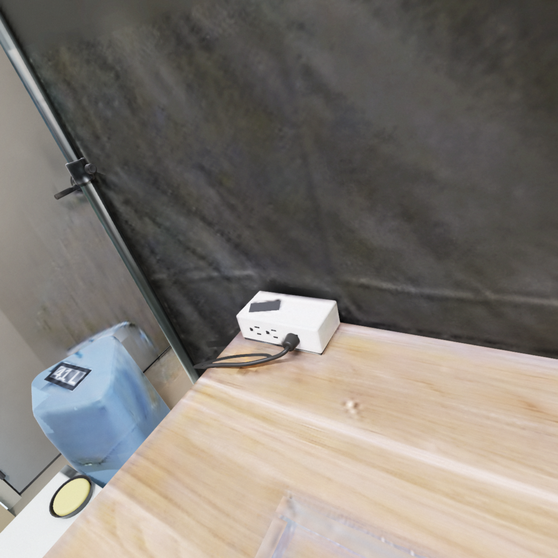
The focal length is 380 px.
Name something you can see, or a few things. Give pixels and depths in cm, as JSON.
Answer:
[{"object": "dark dish", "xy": [84, 477], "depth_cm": 110.6}, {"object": "white power strip", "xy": [309, 331], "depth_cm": 51.5}, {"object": "pale yellow oval disc", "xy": [76, 496], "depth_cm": 104.7}]

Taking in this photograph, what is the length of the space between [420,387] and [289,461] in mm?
176

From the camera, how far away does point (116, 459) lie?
3.945 feet

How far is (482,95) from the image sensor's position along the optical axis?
1.136ft

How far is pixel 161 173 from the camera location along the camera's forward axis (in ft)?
1.843

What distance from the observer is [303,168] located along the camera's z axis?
46.7 centimetres

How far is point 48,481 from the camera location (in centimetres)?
153.0

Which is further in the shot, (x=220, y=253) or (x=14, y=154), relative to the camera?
(x=14, y=154)

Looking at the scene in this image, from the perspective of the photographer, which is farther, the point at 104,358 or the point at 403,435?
the point at 104,358

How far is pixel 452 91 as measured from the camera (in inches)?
14.07

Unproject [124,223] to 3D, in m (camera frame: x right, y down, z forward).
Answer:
(-0.256, -0.091, 0.627)

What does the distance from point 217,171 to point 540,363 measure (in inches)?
18.24

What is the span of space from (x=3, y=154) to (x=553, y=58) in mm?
1614

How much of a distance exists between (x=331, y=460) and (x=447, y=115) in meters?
0.368

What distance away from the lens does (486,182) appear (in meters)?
0.385

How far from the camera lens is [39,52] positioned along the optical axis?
49.1 cm

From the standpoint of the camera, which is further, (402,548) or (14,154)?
(14,154)

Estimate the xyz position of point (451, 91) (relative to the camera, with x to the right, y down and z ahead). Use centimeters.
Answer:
(16.2, -17.7, 35.7)
